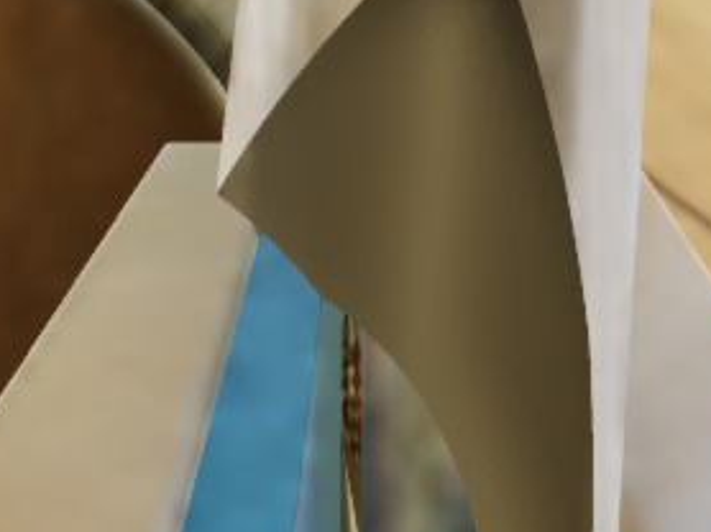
Question: Can you tell how far the spot at pixel (78, 241) is from the camera in metres? Round it.
Answer: 0.16 m

Question: From the camera, how far is the spot at pixel (645, 182) in metres? Round it.
Answer: 0.08 m

Question: What's the range from the camera to the spot at pixel (85, 44) in metres? Round it.
Answer: 0.17 m

Question: Report the depth value at the spot at pixel (277, 500). Answer in metres. Round it.
Answer: 0.05 m

Question: From the camera's point of view, which is nearer: the spot at pixel (361, 234) or the spot at pixel (673, 8)?
Answer: the spot at pixel (361, 234)

